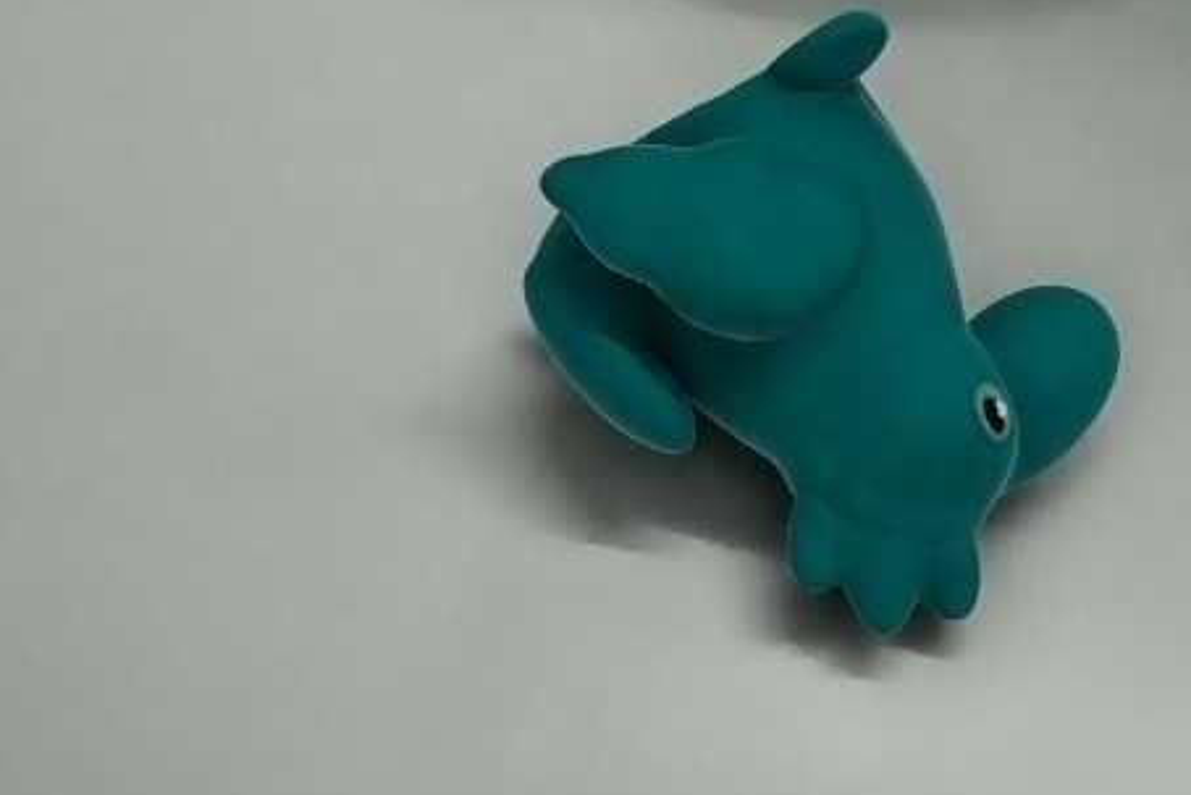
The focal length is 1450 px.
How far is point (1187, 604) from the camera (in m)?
0.194
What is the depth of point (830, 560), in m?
0.182
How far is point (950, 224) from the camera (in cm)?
23.0
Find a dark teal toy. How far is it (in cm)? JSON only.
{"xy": [678, 234], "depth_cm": 17.1}
